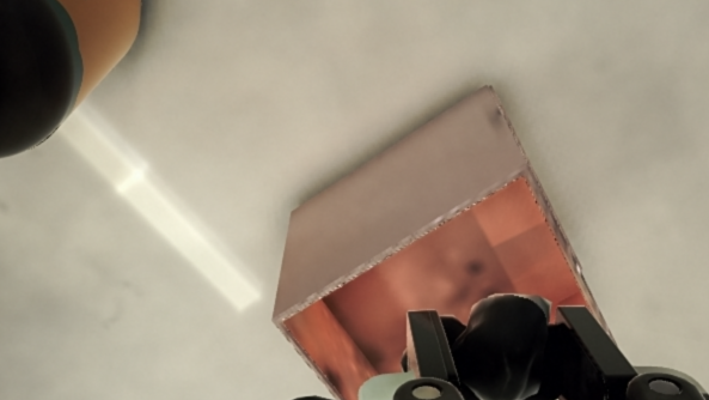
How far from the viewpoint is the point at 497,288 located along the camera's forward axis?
23.1 cm

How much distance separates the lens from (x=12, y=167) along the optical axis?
242mm

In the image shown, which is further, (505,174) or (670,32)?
(670,32)

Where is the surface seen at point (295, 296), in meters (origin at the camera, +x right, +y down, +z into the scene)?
(-0.016, 0.026, 0.193)

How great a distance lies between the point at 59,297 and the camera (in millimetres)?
267

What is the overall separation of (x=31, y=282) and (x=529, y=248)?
0.595 ft

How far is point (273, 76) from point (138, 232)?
0.078 meters

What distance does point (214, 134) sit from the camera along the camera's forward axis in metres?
0.238

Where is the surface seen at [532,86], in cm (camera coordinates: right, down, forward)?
(5.8, -3.7, 23.4)

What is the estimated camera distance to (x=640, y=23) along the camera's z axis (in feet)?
0.740

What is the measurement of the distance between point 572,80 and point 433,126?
48 millimetres

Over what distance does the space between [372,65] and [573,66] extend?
6.5 centimetres

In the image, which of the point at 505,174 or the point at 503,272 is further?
the point at 503,272

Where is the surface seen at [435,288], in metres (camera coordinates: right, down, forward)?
(0.026, 0.029, 0.229)

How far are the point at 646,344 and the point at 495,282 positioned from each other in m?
0.095

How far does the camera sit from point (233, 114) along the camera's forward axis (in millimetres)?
235

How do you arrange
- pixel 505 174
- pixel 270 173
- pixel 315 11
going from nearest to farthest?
pixel 505 174 < pixel 315 11 < pixel 270 173

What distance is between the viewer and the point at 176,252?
25.9 cm

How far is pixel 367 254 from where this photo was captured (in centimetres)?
18.7

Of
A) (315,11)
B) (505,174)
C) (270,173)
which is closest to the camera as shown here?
(505,174)

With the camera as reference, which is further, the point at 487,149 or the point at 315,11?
the point at 315,11

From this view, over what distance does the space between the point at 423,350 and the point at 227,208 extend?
126mm

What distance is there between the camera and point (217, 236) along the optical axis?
0.841 ft
